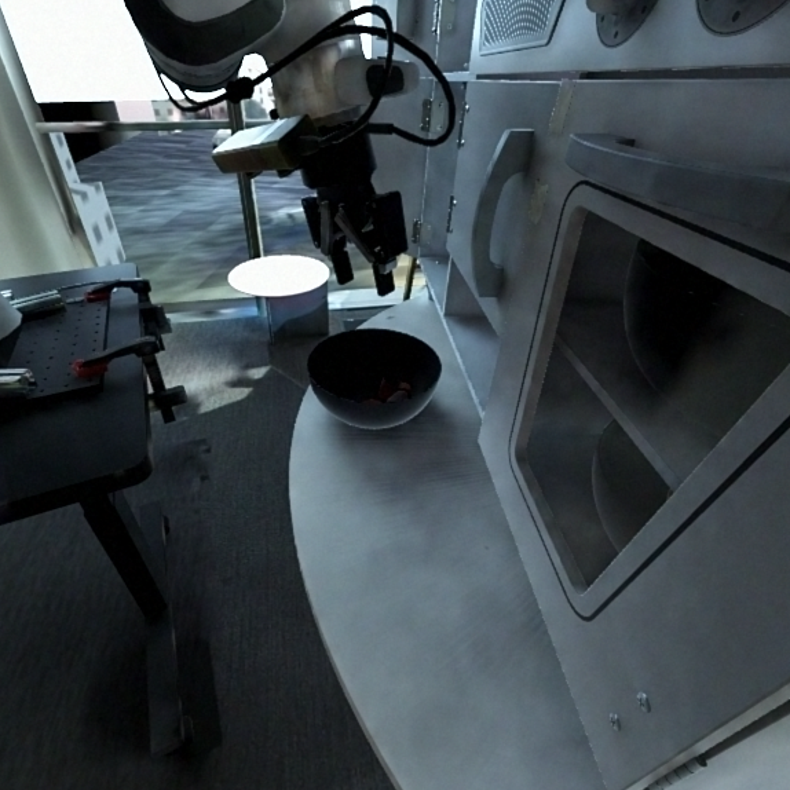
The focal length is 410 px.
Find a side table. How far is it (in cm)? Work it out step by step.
Location: (292, 299)
Opposite edges: (274, 256), (290, 338)
Span in pixels = sqrt((290 - 274)^2 + (338 - 256)^2) = 84 px
Physical span: about 41.1 cm
Distance = focal length * physical span / span in pixels = 410 * 41.1 / 84 = 200.6 cm
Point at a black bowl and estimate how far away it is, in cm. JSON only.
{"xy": [355, 379], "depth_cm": 59.8}
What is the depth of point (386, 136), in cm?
76.5
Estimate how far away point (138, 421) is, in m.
0.468
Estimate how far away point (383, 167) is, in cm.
79.7
